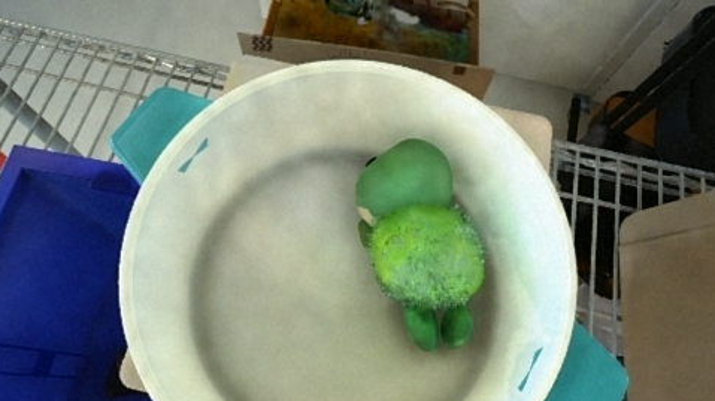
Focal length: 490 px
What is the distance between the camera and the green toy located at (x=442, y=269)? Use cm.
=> approx. 16.8 centimeters
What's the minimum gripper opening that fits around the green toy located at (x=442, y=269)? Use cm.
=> approx. 4.0 centimeters
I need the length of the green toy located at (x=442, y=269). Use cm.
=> approx. 7.5 centimeters
